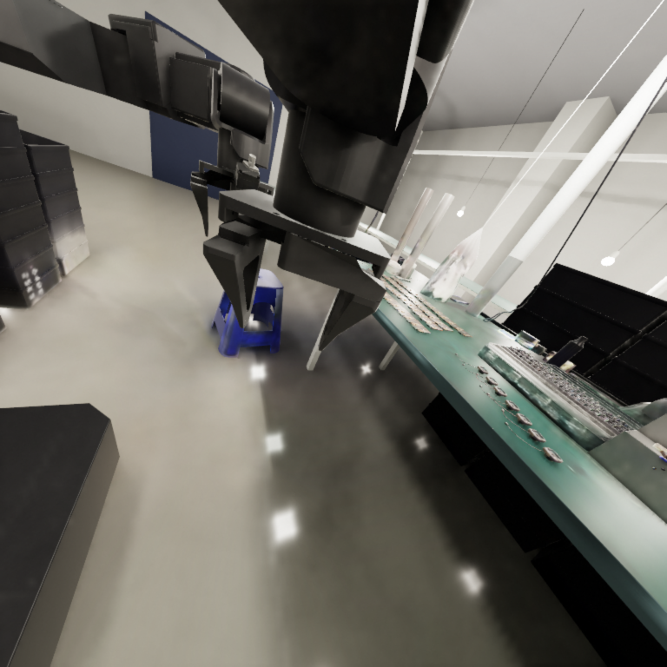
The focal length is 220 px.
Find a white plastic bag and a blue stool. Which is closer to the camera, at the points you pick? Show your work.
White plastic bag: pixel (466, 256), depth ≈ 98.0 cm
Blue stool: pixel (232, 342), depth ≈ 127.0 cm
Comparison: 98.0 < 127.0
Closer: white plastic bag
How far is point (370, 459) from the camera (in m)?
1.101
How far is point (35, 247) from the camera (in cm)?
109.4
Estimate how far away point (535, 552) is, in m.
1.024
